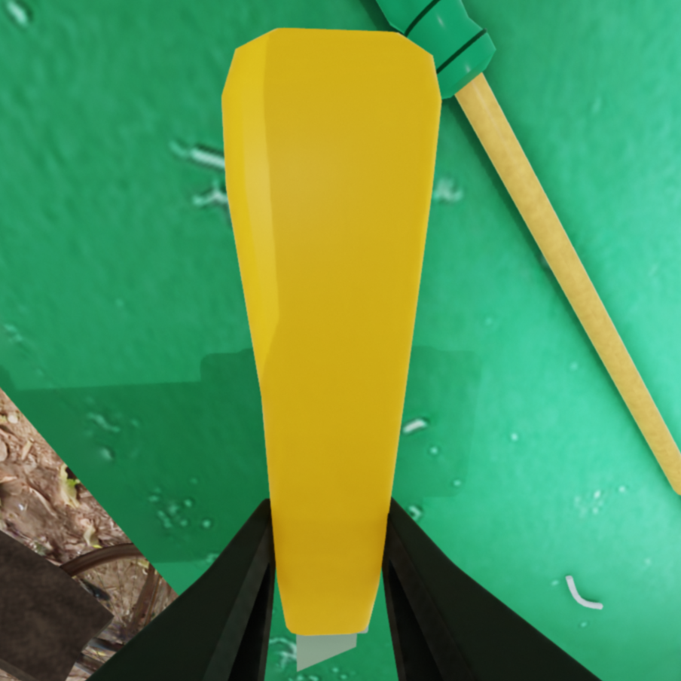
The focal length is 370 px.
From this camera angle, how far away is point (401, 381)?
74 mm

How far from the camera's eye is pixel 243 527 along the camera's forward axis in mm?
81

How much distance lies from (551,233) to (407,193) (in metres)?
0.07

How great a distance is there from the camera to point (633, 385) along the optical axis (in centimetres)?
13.3

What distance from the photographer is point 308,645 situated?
111 mm

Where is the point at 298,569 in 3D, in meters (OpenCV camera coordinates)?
(-0.010, 0.056, 0.090)

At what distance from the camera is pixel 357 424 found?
0.250 feet

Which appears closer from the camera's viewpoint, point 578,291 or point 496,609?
point 496,609

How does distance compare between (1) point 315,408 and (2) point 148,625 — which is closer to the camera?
(2) point 148,625

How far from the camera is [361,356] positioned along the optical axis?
0.07m

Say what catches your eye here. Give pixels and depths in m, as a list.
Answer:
- yellow utility knife (358, 154): 0.058 m

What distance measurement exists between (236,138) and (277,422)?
0.167ft

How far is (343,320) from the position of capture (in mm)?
68

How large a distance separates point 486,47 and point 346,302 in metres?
0.08

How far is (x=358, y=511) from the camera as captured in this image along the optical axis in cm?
8.5

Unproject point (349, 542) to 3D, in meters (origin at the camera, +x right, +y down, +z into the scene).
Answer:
(0.002, 0.048, 0.088)

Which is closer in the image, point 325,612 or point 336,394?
point 336,394
